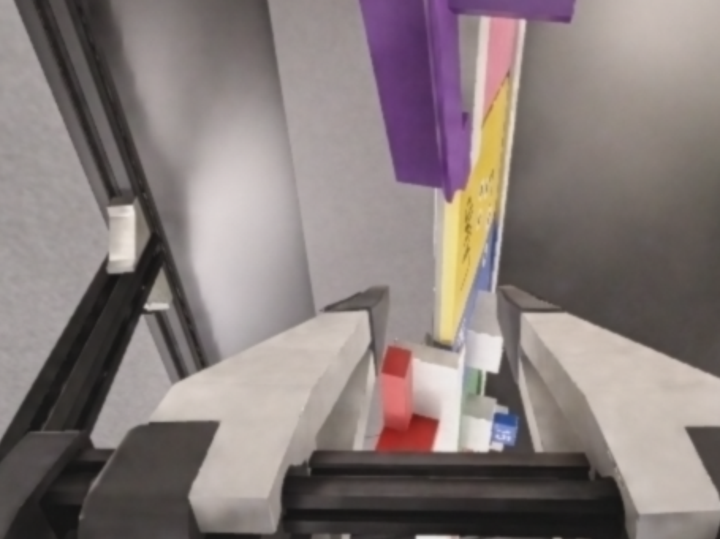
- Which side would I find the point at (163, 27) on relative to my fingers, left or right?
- Left
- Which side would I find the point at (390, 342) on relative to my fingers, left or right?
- Left
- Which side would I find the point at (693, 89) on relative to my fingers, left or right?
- Right
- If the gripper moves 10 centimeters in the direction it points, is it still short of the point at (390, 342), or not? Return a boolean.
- True
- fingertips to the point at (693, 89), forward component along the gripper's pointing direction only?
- 18.7 centimeters
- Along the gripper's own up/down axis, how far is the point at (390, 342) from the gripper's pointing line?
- Down 14.2 centimeters
